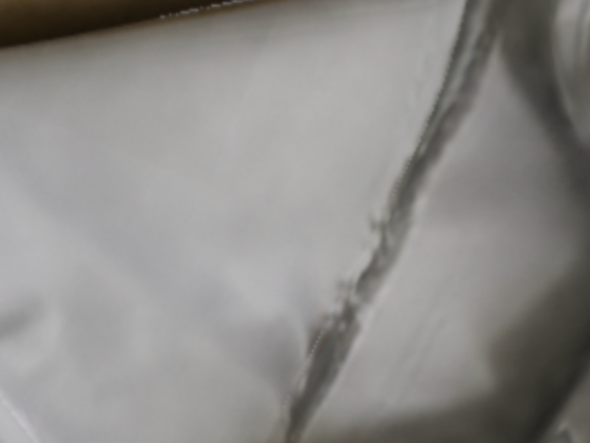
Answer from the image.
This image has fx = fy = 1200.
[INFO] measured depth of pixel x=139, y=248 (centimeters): 26
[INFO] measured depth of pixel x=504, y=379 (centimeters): 25
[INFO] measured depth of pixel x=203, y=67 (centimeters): 25
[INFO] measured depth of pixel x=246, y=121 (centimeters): 25
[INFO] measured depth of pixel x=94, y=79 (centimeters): 25
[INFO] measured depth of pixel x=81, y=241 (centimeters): 26
